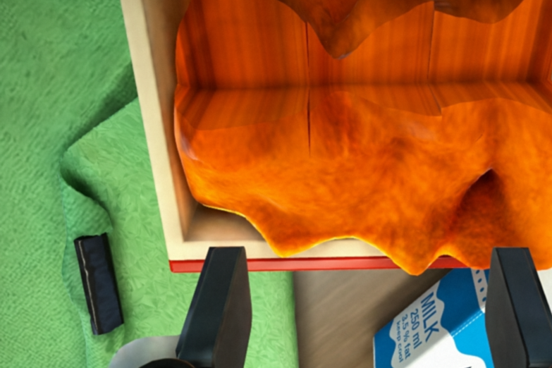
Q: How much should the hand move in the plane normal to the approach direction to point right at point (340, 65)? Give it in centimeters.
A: Shift 0.7 cm to the left and 3.1 cm up.
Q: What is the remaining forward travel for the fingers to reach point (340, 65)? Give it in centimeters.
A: 5.3 cm ahead.
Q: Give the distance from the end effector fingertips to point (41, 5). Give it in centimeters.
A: Around 17.6 cm, I'd say.
